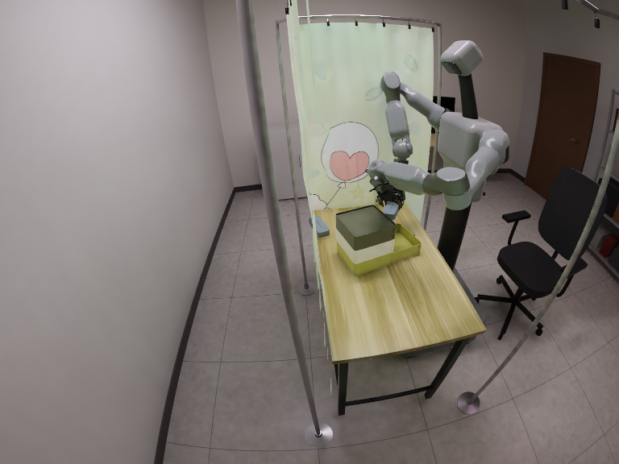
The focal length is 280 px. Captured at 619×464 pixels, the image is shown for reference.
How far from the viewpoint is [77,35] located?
2.350ft

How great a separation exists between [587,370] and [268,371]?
2310 mm

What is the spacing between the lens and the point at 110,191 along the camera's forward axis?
1.131 metres

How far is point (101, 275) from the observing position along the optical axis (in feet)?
3.310

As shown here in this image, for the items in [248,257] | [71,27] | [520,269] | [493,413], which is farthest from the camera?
[248,257]

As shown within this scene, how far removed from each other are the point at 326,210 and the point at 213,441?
5.038 feet

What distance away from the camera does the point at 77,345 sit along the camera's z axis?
0.767 metres

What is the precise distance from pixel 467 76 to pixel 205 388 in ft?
7.109

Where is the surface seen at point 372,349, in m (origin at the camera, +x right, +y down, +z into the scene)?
(0.218, 0.403, 0.880)

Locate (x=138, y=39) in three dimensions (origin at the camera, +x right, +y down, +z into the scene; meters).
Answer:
(-1.098, -1.232, 1.237)

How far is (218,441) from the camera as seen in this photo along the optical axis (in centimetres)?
117.8

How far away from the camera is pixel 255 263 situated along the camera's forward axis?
2.468 meters

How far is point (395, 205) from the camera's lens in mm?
1360

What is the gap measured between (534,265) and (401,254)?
1108 millimetres

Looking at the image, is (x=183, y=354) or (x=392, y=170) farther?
(x=183, y=354)

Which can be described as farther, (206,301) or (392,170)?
(206,301)

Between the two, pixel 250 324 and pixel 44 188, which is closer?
pixel 44 188

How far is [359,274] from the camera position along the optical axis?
119.1 centimetres

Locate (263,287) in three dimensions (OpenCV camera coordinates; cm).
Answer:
(-37.8, 45.0, 221.4)

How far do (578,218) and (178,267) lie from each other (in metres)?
2.783

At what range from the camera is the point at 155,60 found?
4.949ft

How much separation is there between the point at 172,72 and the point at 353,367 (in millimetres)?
2537

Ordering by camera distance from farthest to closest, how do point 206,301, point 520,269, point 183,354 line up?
point 206,301 > point 183,354 > point 520,269
